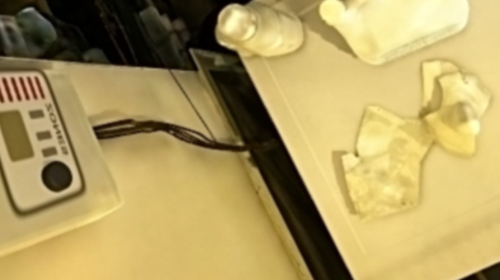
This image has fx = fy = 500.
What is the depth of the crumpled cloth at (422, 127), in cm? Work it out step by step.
Physical span ~ 31.5 cm
Edge pixels: (350, 193), (477, 78)
Span in pixels = sqrt((477 - 350)**2 + (193 - 78)**2) = 171 px
Distance = focal length * physical span / span in pixels = 500 * 31.5 / 171 = 92.1 cm
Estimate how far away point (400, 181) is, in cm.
93.4
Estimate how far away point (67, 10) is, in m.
1.347
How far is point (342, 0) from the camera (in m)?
0.768
